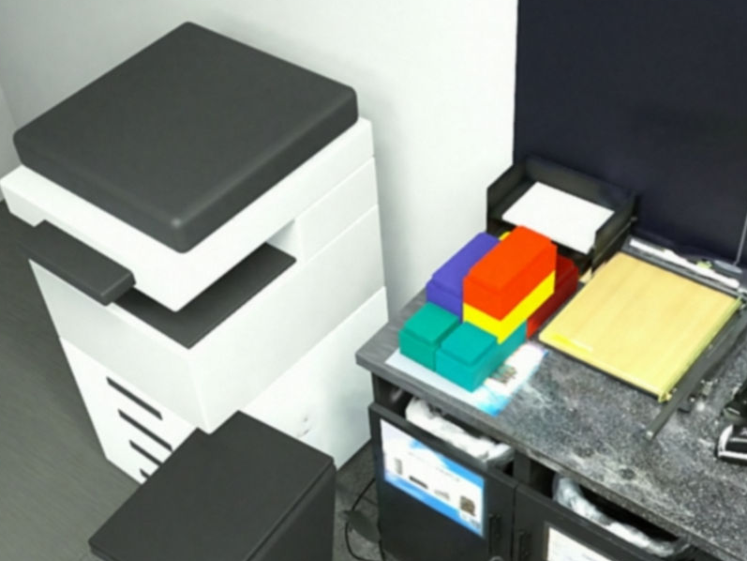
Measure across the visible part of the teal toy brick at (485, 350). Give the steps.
Physical size ≈ 12.1 cm
Edge pixels: (460, 325), (500, 365)
Apparent size = √((500 − 460)² + (365 − 325)²) = 57 px
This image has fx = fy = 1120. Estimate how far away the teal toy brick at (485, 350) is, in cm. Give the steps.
Depth = focal length × physical size ÷ apparent size = 1120 × 12.1 ÷ 57 = 237.8 cm
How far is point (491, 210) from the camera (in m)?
2.538
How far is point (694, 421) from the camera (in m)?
2.183
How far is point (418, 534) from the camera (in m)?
2.781
